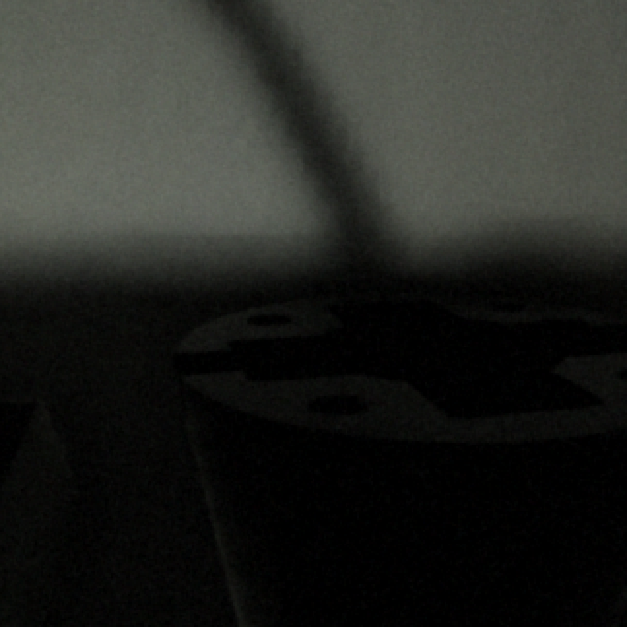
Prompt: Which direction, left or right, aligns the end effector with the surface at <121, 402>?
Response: Left.

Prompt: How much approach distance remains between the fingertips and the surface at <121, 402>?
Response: 0.8 cm.

